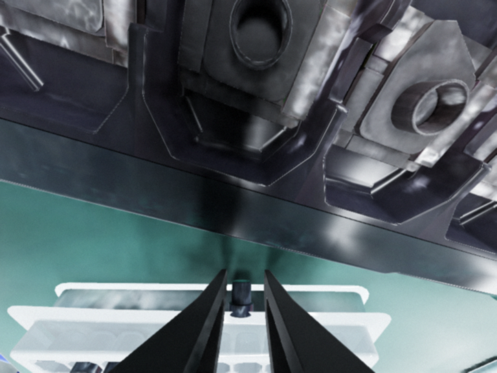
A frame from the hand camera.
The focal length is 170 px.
The sideways and vertical offset from the gripper's axis to point (461, 298) is fifteen centimetres right and three centimetres down.
Distance from the fingertips to point (444, 329): eighteen centimetres.
Point (461, 298) lies ahead of the gripper tips, along the gripper axis, by one centimetre.
The arm brings its fingertips to point (418, 315) by translating the gripper thirteen centimetres right, five centimetres down and two centimetres forward.
